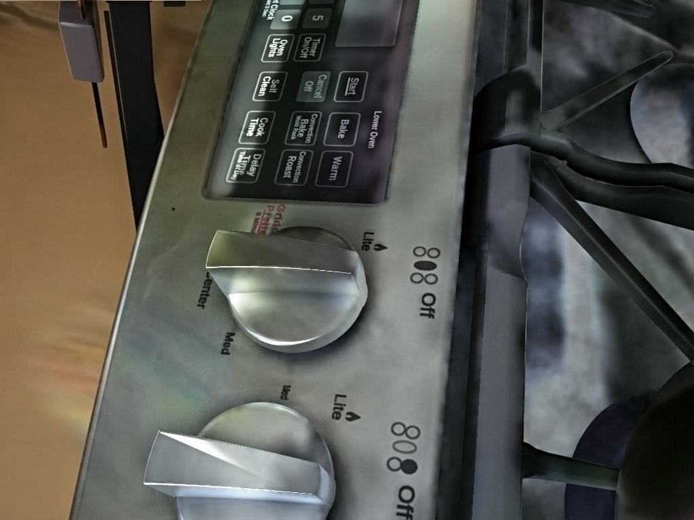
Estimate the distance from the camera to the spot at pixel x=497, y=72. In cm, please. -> Approximately 33 cm.
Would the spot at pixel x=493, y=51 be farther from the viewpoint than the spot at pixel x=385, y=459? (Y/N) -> Y
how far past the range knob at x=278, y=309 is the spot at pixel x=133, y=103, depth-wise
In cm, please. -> The spot at pixel x=133, y=103 is 82 cm farther back.
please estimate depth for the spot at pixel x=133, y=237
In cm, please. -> 123 cm, roughly.
